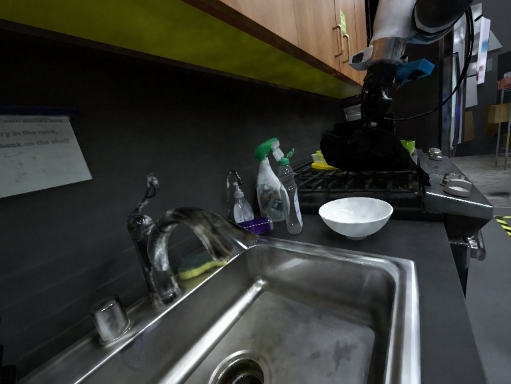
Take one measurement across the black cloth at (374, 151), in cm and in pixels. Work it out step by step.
Actual size ≈ 25.2 cm
Edges: (320, 142), (411, 158)
Size in pixels = sqrt((411 - 320)^2 + (158 - 142)^2) = 92 px
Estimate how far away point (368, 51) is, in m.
0.514
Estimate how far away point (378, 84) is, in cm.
51.5
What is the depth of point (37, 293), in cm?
35.3
